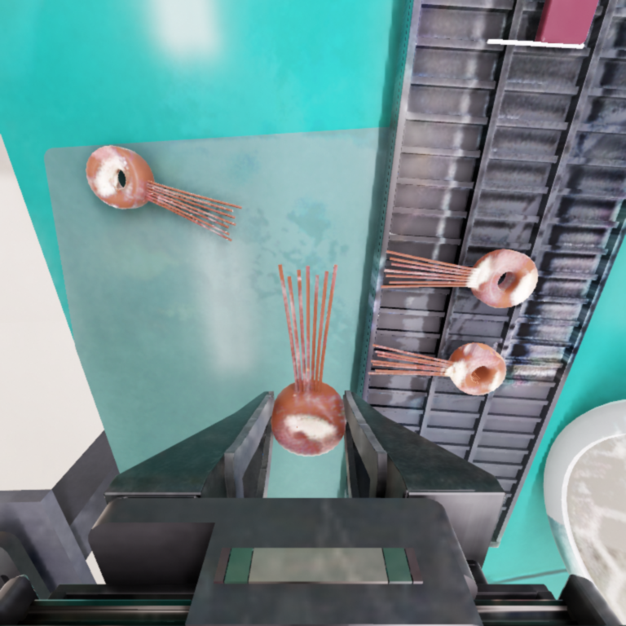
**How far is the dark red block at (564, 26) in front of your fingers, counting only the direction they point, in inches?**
2.3

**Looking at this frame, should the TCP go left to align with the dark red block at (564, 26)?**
No

